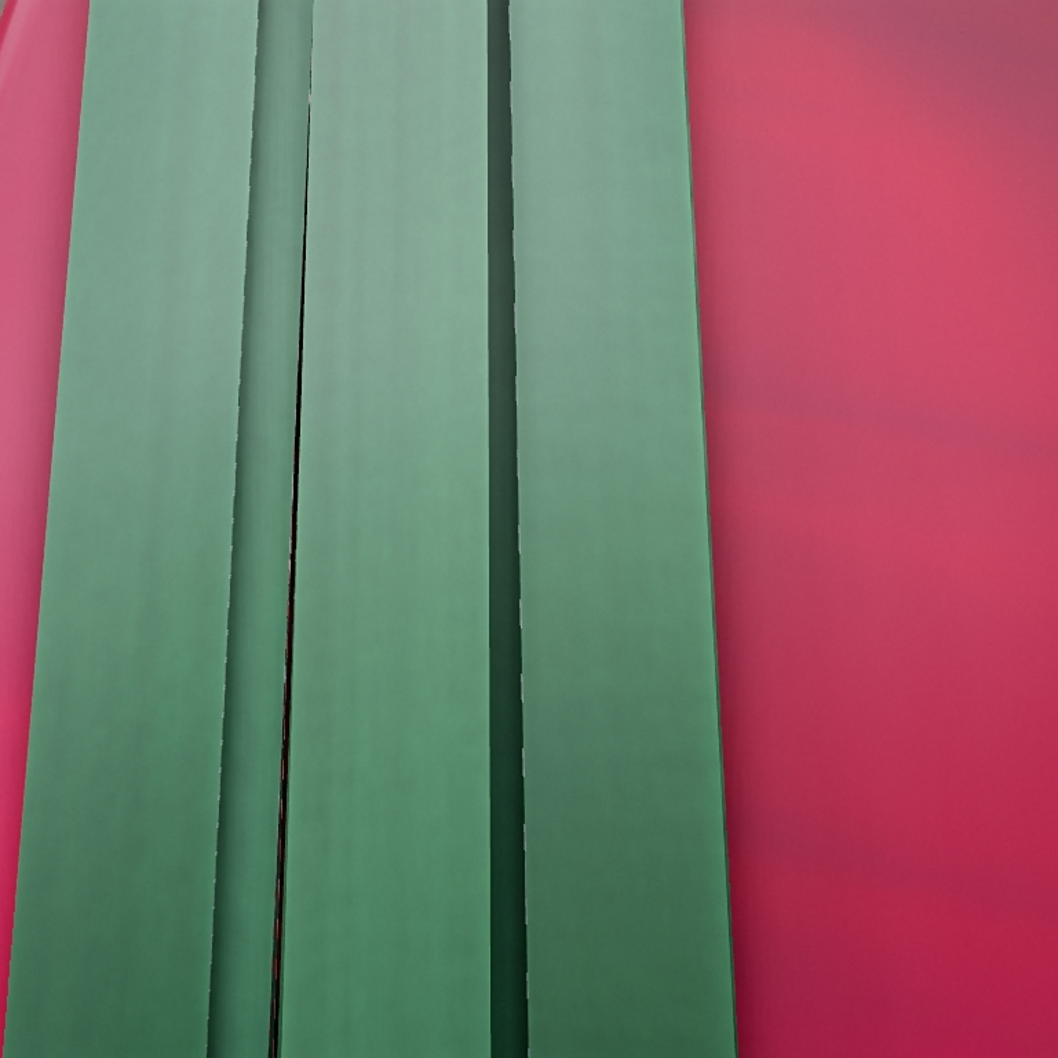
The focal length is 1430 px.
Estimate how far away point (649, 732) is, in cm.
11.5
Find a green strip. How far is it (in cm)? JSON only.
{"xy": [364, 580], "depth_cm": 11.6}
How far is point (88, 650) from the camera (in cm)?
11.8
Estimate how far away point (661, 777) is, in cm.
11.4
